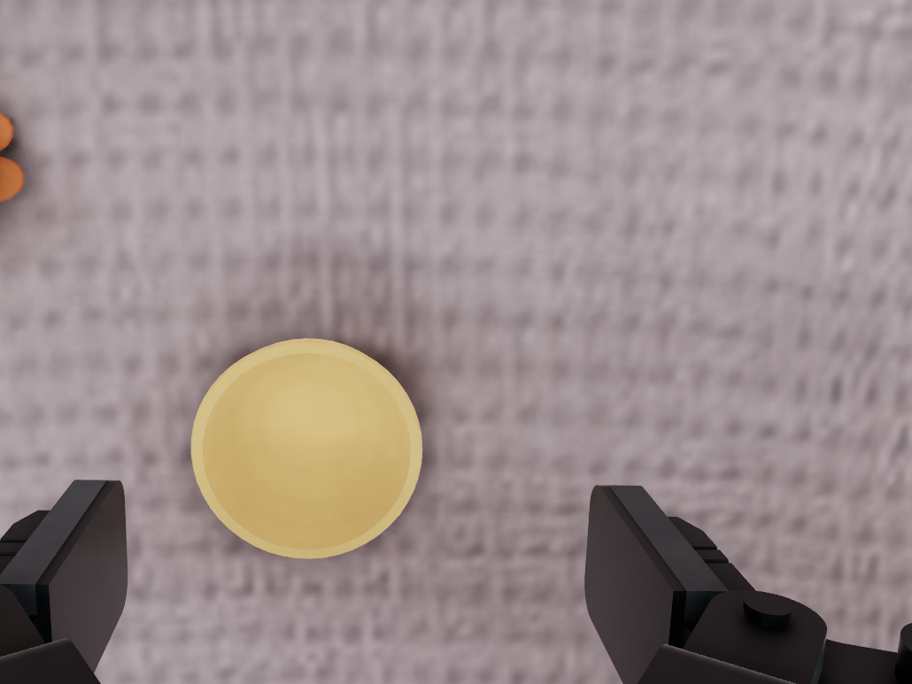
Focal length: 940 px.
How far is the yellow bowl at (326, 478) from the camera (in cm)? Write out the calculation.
Real size ≈ 4.9 cm
Edges: (205, 499), (408, 398)
Size in the image = √((408 − 205)² + (499 − 398)²) = 227 px
Distance from the camera = focal length × real size / size in the image = 940 × 4.9 / 227 = 20.3 cm
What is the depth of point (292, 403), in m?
0.216
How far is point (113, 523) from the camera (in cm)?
14.2
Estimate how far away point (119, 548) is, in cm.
14.6
